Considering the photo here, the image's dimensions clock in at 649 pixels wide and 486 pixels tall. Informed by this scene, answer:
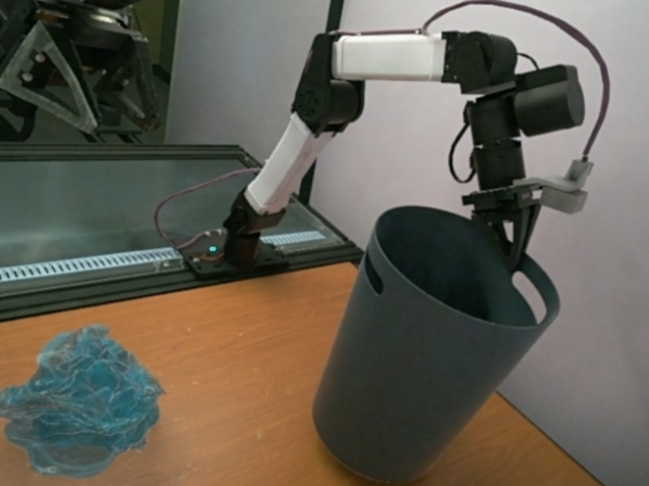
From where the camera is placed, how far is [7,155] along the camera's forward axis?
47.84 inches

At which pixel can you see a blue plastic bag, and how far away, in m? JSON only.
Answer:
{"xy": [76, 378], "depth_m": 0.591}

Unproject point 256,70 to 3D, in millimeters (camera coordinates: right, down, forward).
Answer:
(-180, -458, 1516)

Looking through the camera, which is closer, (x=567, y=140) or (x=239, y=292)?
(x=567, y=140)

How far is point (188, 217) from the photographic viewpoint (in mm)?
1195

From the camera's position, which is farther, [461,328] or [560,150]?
[560,150]

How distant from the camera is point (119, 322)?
84.9 centimetres

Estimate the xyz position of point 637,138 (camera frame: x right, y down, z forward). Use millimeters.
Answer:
(445, -147, 785)

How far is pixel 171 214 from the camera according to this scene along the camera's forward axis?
1.187 m

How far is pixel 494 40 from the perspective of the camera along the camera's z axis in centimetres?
64.0

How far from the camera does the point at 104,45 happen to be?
0.496m

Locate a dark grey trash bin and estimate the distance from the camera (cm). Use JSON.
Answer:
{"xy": [445, 349], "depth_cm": 54.6}

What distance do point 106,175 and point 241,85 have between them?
1.642 feet

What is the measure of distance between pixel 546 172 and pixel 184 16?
1.336 metres

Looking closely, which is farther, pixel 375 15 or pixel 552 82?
pixel 375 15

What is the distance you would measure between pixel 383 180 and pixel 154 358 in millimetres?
614

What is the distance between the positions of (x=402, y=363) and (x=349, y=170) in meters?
0.752

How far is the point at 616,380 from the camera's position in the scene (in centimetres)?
83.6

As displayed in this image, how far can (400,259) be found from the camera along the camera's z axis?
0.734 m
